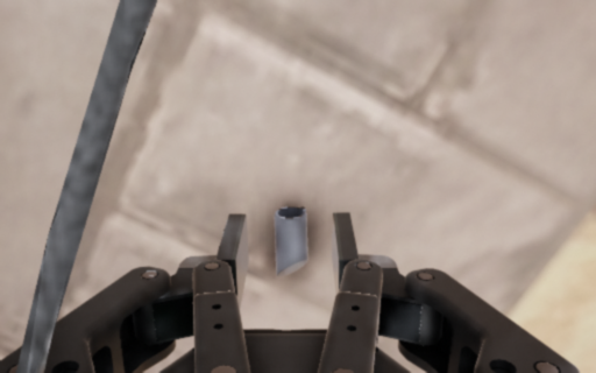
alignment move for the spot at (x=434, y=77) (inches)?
Right 2.4 in / up 2.2 in
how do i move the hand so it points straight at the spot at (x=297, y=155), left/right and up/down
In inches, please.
Right 0.1 in / up 0.8 in
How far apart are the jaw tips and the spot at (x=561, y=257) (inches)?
About 5.4 in
